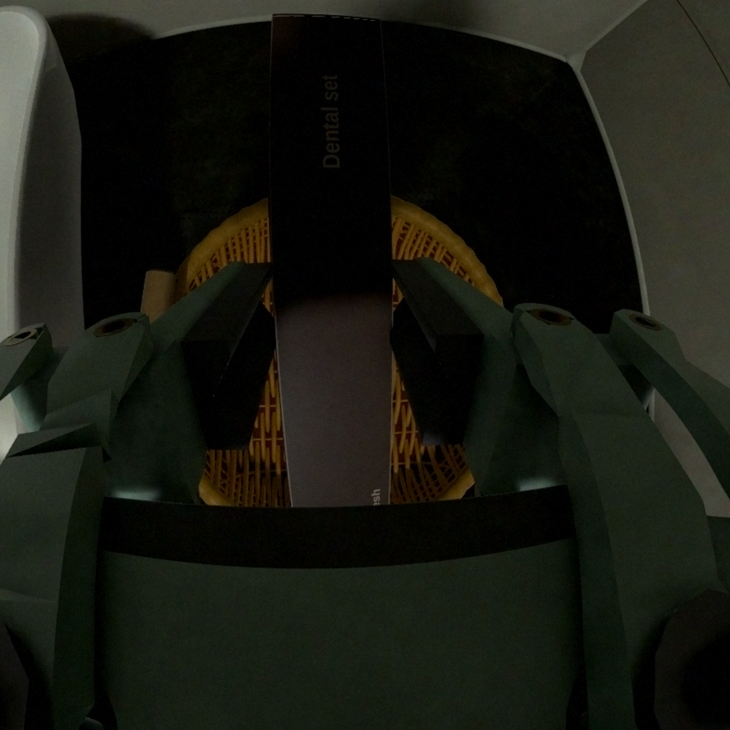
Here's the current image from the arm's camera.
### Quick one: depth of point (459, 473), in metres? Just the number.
0.216

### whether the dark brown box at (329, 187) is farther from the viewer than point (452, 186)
no

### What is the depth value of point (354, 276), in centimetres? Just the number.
9.4

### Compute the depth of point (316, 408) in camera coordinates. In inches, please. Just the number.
3.9

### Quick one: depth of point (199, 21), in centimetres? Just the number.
19.6

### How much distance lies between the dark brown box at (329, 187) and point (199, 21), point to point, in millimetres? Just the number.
296

